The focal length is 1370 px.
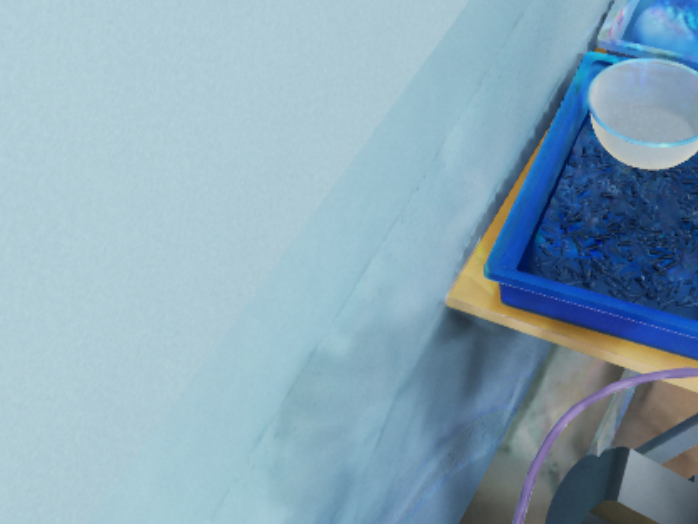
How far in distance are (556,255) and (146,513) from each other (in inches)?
24.04

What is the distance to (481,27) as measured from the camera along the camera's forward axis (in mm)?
1192

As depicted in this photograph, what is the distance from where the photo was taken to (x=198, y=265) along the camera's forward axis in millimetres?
838

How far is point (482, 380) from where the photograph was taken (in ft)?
5.337

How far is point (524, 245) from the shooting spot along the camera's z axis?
139.5 cm

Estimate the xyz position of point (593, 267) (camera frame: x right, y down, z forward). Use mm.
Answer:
(242, 5, 1353)

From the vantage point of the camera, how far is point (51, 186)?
26.17 inches

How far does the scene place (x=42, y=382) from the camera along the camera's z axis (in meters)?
0.718

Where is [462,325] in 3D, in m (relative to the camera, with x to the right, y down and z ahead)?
(0.121, 0.067, 1.460)

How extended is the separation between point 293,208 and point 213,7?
222 millimetres

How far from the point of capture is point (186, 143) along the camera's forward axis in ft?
2.538

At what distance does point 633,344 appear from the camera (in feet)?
4.315

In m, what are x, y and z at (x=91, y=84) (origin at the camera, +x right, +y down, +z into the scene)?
(-0.124, -0.086, 0.667)

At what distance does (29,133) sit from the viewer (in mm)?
634
